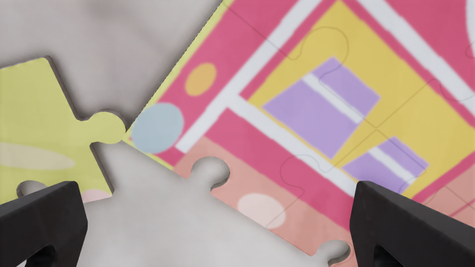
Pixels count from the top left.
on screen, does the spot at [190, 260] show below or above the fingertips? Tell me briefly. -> In the picture, the spot at [190, 260] is below the fingertips.
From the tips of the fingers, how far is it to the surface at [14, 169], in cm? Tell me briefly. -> Distance from the claw tips to the surface at [14, 169] is estimated at 6.5 centimeters.
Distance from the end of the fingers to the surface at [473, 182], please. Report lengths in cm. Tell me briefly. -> The straight-line distance between the gripper tips and the surface at [473, 182] is 7.9 centimeters.
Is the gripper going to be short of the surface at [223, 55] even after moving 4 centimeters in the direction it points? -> no
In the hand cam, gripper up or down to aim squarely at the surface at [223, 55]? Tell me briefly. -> Pointing the TCP at the surface at [223, 55] means moving it in the image up.
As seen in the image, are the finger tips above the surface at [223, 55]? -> No.
